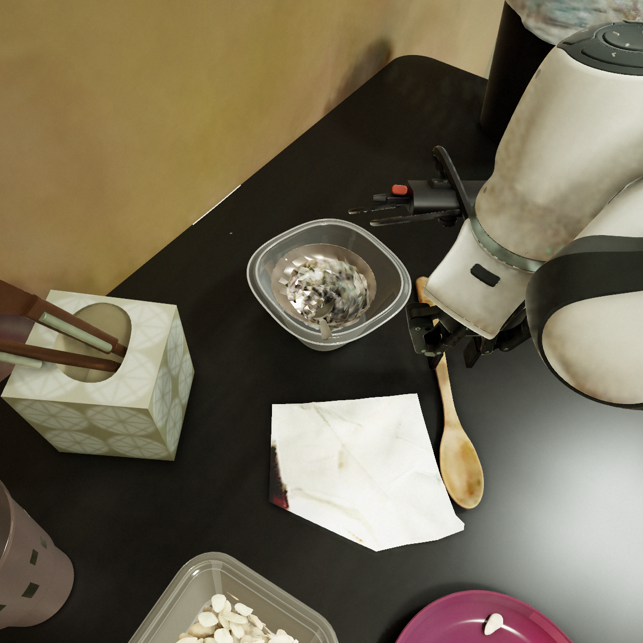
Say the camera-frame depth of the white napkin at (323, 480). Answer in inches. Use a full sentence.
The distance from the camera to the white napkin at (323, 480) comes out to 19.6 inches.

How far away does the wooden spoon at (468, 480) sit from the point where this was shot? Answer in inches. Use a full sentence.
The distance from the camera to the wooden spoon at (468, 480) comes out to 19.9 inches.

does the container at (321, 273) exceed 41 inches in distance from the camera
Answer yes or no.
no

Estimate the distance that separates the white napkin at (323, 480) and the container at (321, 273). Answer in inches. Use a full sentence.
The actual distance between the white napkin at (323, 480) and the container at (321, 273) is close to 9.9 inches.

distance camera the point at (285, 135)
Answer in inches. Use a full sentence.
By my estimate, the point at (285, 135) is 32.1 inches from the camera.

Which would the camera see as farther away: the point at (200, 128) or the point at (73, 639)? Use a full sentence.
Depth comparison of the point at (200, 128) and the point at (73, 639): the farther is the point at (200, 128).

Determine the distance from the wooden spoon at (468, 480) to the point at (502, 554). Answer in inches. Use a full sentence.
The vector from the wooden spoon at (468, 480) to the point at (502, 554) has a length of 2.9 inches.

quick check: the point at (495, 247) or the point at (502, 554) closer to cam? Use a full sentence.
In the depth comparison of the point at (495, 247) and the point at (502, 554), the closer one is the point at (495, 247).

